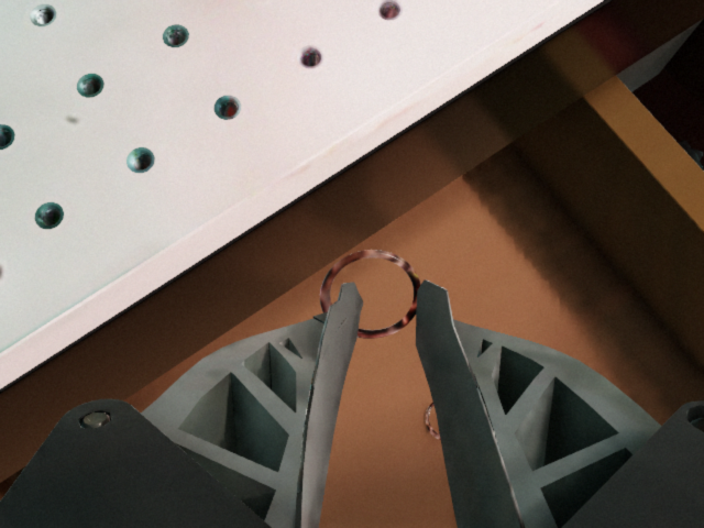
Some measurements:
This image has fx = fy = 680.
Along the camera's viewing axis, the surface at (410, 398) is 335 millimeters out.
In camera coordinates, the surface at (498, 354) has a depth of 99 millimeters.
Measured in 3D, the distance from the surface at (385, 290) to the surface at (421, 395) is 56 millimeters.
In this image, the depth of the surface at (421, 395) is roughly 336 millimeters.
